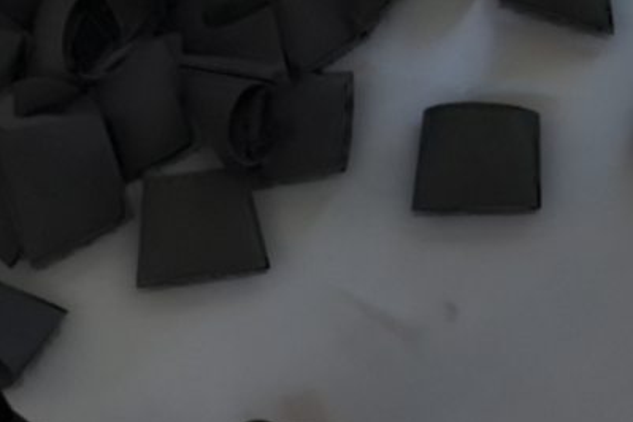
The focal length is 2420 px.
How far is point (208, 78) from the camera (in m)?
0.820
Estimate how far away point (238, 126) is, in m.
0.822
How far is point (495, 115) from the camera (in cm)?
80.0
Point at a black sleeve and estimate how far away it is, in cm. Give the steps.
Location: (503, 154)
Endpoints: (417, 156), (540, 156)
Apparent span = 540 - 417 = 123 px
Actual span ≈ 4.1 cm
Distance from the camera = focal length × actual span / apparent span = 2420 × 4.1 / 123 = 80.7 cm
